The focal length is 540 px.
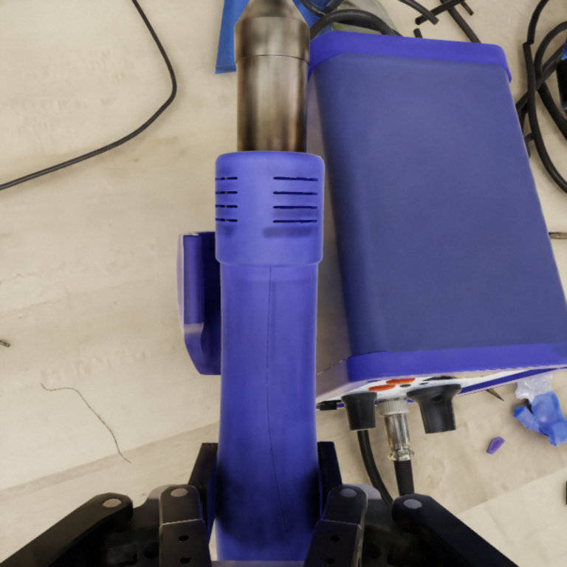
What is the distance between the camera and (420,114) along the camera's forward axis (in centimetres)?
22.5

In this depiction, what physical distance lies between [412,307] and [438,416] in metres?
0.088

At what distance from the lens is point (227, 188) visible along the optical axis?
16.8 cm

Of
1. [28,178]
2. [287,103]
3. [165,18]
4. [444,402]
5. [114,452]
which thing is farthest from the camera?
[165,18]

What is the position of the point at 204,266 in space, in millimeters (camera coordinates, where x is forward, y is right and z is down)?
(228, -33, -7)

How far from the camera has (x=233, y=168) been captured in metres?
0.165

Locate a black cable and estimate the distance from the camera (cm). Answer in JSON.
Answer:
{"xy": [534, 125], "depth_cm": 40.9}

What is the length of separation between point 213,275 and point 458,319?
102mm

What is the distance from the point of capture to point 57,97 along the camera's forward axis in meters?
0.345

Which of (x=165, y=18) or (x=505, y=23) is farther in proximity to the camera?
(x=505, y=23)

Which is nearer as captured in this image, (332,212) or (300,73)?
(300,73)

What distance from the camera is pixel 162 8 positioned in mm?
385

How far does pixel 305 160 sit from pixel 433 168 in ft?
0.248

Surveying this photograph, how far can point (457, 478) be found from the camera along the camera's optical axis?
1.063 feet

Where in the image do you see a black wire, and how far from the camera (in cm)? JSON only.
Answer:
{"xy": [40, 173], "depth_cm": 31.5}

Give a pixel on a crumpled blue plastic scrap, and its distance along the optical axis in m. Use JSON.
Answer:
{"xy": [548, 423], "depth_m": 0.338}

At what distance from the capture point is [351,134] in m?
0.215

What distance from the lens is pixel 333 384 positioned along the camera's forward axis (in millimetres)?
211

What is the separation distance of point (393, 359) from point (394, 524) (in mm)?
55

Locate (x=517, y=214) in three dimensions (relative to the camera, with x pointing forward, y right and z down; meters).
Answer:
(0.219, 0.096, -0.028)
